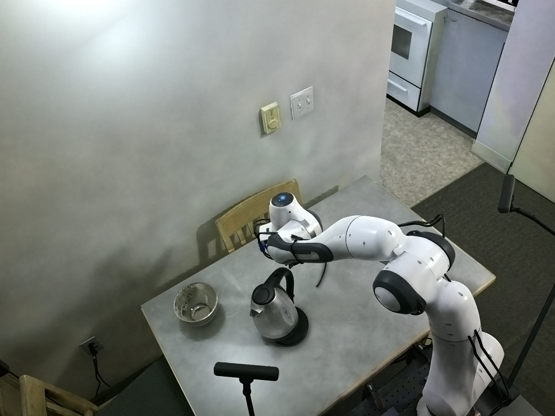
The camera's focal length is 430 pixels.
[request] Which sits closer to the camera, the bowl at column 197, row 301 or pixel column 433, row 337, in this frame?
[reply] pixel column 433, row 337
[request] For this image, is pixel column 252, row 213 less than 0.9 metres away from the camera?
[reply] no
[request] How much distance separates the camera from pixel column 429, row 389? Report lengths in m. Number only.
[reply] 1.03
[request] How far into the scene is pixel column 502, row 215, counting from the camera? Report lengths in m. Number only.
[reply] 2.78
[request] depth check: pixel column 306, row 263 beyond pixel column 551, row 242?
[reply] no
[request] How far into the scene is pixel column 255, row 272, counting from the camera? Report lengths in m. Number only.
[reply] 1.78
[request] Roughly how far is pixel column 252, row 213 from the bowl at column 197, row 301 in the actual scene? Report lengths in m. Number only.
[reply] 0.45
